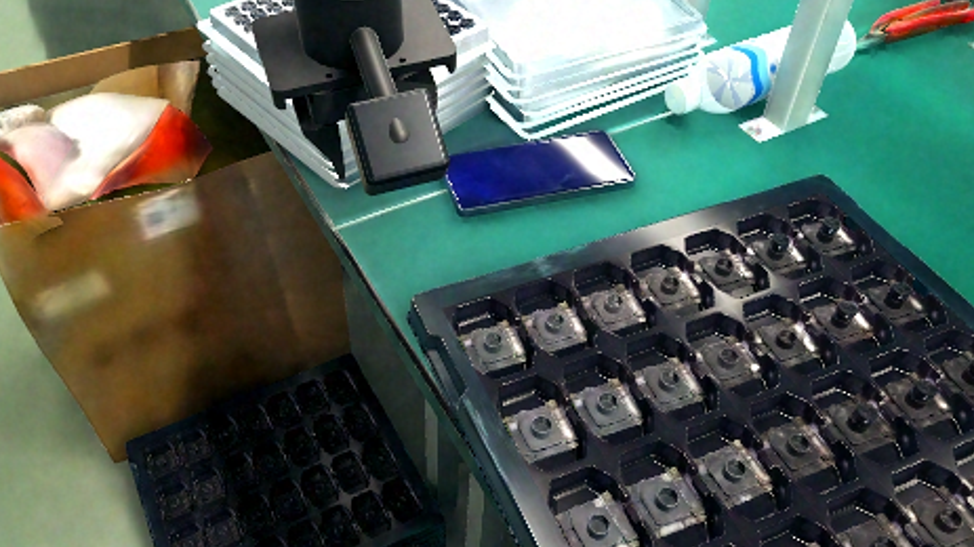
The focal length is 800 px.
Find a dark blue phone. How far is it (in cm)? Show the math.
Pixel: (548, 158)
Endpoints: (446, 188), (624, 158)
Size in the image = √((624 - 446)² + (188 - 158)²) = 181 px
Physical size ≈ 17.4 cm
Depth = focal length · physical size / size in the image = 800 · 17.4 / 181 = 76.9 cm
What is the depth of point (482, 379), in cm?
57.5
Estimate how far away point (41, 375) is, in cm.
152.0
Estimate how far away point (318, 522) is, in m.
1.221
